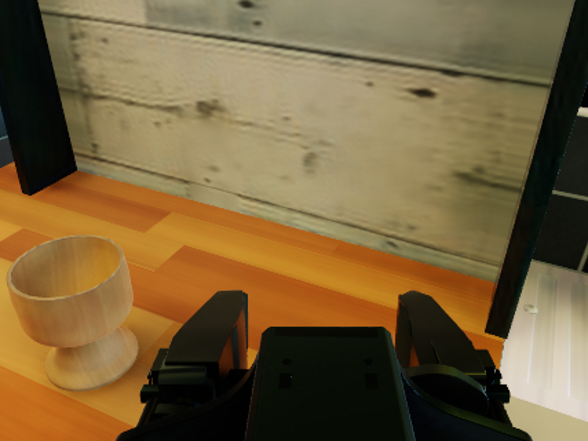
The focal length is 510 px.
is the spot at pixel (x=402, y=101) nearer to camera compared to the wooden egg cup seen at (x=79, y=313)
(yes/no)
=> No.
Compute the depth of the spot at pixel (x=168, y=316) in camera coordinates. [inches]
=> 10.9 in.
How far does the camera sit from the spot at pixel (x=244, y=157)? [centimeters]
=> 34.1 cm.
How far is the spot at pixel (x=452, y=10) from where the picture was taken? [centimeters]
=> 24.2 cm.
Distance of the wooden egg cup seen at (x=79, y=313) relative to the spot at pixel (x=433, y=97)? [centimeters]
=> 19.7 cm.
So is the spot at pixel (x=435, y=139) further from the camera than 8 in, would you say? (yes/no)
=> Yes.
